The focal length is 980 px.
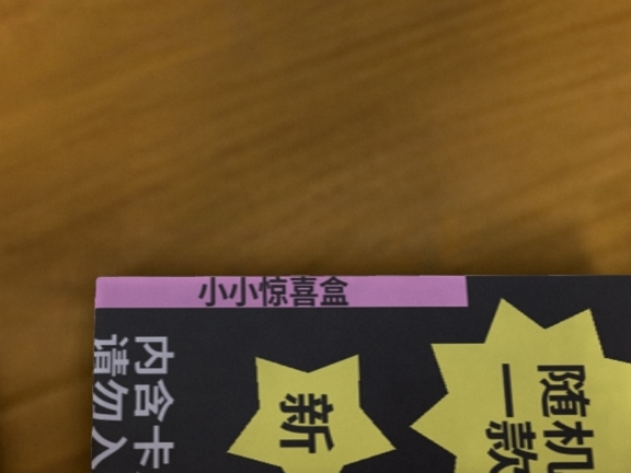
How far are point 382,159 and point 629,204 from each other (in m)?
0.027

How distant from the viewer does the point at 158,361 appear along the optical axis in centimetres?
7.6

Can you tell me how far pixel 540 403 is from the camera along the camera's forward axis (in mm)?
75

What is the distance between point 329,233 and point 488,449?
1.40 inches

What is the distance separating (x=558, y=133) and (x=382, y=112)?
1.9cm

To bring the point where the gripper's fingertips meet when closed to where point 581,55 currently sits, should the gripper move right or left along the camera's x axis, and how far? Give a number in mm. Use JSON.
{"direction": "right", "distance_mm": 22}

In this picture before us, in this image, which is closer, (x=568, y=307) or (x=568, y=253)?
(x=568, y=307)

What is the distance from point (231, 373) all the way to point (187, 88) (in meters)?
0.043

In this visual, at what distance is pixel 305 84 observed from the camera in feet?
0.356

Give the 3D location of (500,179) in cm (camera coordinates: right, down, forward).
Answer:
(2.0, -0.6, 10.5)

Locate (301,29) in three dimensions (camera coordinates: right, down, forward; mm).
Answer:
(-2, -24, 111)

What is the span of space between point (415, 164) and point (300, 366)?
37mm

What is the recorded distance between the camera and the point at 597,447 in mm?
74

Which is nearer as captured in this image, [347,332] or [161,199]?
[347,332]

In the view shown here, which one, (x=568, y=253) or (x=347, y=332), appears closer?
(x=347, y=332)

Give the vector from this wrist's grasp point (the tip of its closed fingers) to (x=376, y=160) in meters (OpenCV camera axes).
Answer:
(-0.002, -0.023, 0.020)

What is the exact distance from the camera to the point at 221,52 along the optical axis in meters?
0.110

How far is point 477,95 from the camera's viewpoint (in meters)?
0.108

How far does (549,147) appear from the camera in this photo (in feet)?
0.347

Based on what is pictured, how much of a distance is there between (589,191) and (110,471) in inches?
2.31

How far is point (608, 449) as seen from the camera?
0.243 ft

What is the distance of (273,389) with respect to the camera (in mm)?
75

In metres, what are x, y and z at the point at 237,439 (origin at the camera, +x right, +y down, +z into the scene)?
(-0.006, 0.015, 0.074)

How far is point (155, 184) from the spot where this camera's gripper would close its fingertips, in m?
0.038
